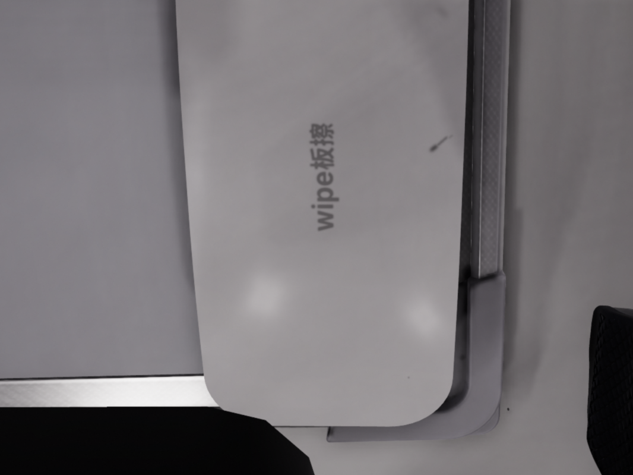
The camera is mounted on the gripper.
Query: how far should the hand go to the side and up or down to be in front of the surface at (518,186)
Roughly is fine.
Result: 6 cm right and 1 cm up to line up with the surface at (518,186).
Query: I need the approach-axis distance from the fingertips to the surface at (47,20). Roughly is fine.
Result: That'd be 7 cm.
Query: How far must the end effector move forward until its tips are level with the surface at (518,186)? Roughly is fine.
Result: The surface at (518,186): 8 cm.
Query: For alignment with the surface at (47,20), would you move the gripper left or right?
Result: For the surface at (47,20), it's left.
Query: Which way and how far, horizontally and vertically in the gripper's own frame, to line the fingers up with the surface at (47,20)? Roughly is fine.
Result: To line the gripper up with the surface at (47,20) in its own frame, it should move 6 cm left and 6 cm up.
